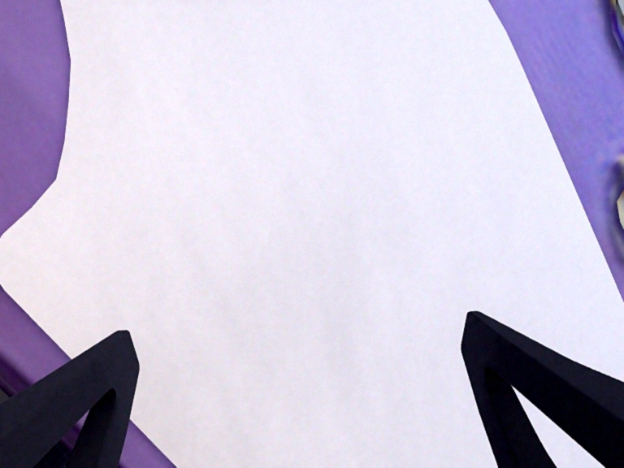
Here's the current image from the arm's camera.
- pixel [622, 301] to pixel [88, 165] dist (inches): 12
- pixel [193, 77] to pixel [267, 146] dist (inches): 2
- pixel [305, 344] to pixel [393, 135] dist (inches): 5
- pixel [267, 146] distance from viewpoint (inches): 9
